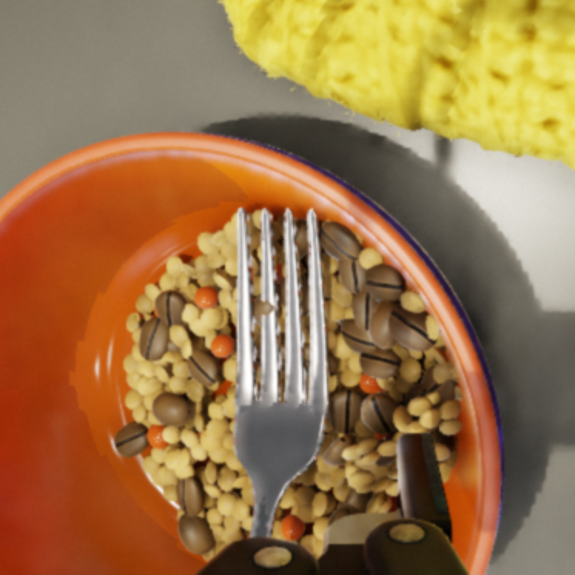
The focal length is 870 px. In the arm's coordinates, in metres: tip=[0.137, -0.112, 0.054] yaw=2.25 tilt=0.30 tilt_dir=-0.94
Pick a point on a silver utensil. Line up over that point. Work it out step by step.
Silver utensil: at (270, 458)
Going straight down, the gripper lands at: (543, 394)
Error right in the picture ~ -0.063 m
Error up in the picture ~ -0.015 m
Picture right, in the arm's axes = (cos(yaw), sin(yaw)) = (cos(2.25), sin(2.25)) = (-0.628, 0.778)
Picture up, in the arm's axes = (-sin(yaw), cos(yaw)) = (-0.778, -0.628)
Move = error right * picture right + error up * picture up = -0.063 * (-0.628, 0.778) + (-0.015) * (-0.778, -0.628) = (0.051, -0.040) m
Goal = tip + move = (0.137, -0.112) + (0.051, -0.040) = (0.188, -0.152) m
Length of the move = sqrt(0.051**2 + (-0.040)**2) = 0.065 m
Lined up already (within 0.02 m)? 0.065 >= 0.02, so no
